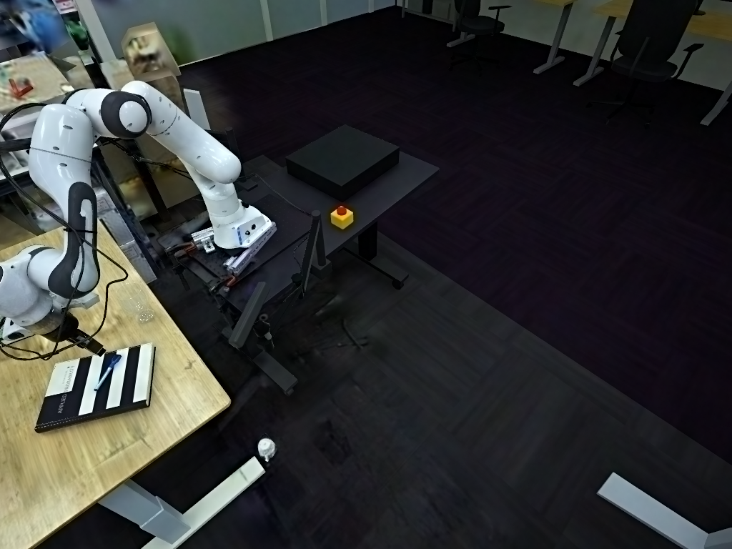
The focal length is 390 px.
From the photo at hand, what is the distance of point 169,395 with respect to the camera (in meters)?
1.161

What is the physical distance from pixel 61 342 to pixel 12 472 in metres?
0.405

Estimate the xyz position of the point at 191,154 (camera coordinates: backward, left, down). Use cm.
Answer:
(-113.9, 51.0, -34.9)

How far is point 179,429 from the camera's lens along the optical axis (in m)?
1.092

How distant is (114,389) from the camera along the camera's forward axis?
1.145 meters

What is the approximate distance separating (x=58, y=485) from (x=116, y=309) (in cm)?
57.6

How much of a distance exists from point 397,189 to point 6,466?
1614 millimetres

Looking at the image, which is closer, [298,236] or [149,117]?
[149,117]

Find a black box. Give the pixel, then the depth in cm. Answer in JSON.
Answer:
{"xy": [343, 154], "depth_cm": 183.8}

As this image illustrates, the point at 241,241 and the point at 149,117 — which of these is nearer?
the point at 149,117

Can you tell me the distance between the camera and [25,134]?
1.704m

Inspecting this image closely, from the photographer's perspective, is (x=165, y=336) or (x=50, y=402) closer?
(x=50, y=402)

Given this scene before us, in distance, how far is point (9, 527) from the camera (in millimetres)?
930

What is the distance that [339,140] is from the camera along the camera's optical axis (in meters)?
1.928

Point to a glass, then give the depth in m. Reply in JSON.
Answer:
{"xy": [134, 302], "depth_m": 1.252}

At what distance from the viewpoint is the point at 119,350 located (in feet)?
4.057

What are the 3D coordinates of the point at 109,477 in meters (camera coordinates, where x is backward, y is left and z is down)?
(-1.006, 0.663, 0.524)

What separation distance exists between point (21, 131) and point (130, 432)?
1477mm

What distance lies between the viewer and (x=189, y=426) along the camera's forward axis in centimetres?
109.9
